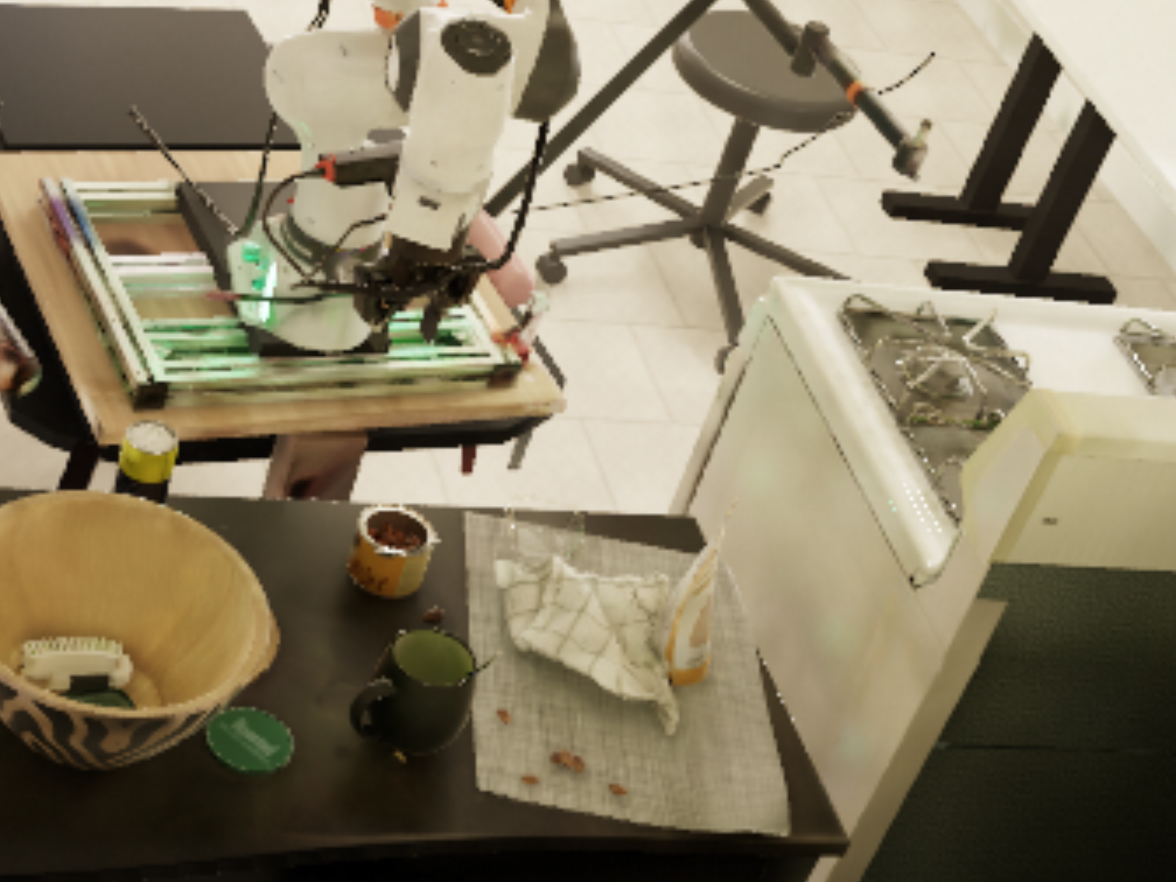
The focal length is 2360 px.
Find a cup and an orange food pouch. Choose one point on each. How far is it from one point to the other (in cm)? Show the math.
Cup: at (411, 666), depth: about 240.7 cm
Orange food pouch: at (691, 617), depth: about 250.1 cm
Offset across the image: about 30.2 cm
Depth offset = 250.1 - 240.7 = 9.4 cm
Distance = sqrt(offset across the image^2 + depth offset^2) = sqrt(30.2^2 + 9.4^2) = 31.6 cm
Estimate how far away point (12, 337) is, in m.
2.780
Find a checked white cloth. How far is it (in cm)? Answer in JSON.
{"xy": [554, 617], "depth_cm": 252.3}
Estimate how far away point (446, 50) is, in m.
2.125
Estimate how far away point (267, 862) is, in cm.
224.0
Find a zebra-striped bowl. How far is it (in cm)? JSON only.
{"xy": [85, 568], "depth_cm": 235.9}
